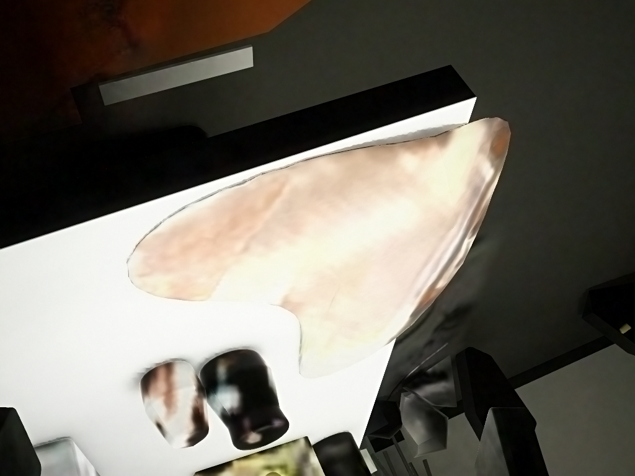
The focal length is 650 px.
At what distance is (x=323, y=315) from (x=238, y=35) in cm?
71.7

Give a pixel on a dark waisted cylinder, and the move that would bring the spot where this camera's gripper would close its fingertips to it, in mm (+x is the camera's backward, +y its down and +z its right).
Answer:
[244,392], offset (-357, 87, -43)

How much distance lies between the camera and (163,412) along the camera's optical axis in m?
0.460

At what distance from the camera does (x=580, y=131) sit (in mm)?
1922

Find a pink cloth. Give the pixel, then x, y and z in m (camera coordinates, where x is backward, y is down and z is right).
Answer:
(307, 227), at (-0.401, -0.007, -0.006)

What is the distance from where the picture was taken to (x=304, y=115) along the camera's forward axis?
36.5cm

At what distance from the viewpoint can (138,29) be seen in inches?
39.46

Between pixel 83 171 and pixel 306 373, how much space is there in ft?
2.237

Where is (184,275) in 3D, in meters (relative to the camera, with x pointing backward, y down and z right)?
(-0.389, 0.022, -0.080)

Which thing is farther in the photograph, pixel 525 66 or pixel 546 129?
pixel 546 129

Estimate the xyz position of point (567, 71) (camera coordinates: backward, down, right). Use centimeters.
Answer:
(-163.6, -41.9, 63.0)

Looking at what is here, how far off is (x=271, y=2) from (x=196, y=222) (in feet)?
2.651

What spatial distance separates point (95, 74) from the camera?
103.4 cm

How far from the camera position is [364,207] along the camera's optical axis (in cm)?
41.1

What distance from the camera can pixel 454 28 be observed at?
1328mm

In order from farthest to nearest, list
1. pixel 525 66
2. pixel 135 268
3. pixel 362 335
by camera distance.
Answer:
1. pixel 525 66
2. pixel 362 335
3. pixel 135 268

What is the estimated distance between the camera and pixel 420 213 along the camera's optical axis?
17.59 inches

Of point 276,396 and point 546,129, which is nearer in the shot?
point 276,396

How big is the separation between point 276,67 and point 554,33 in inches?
27.40
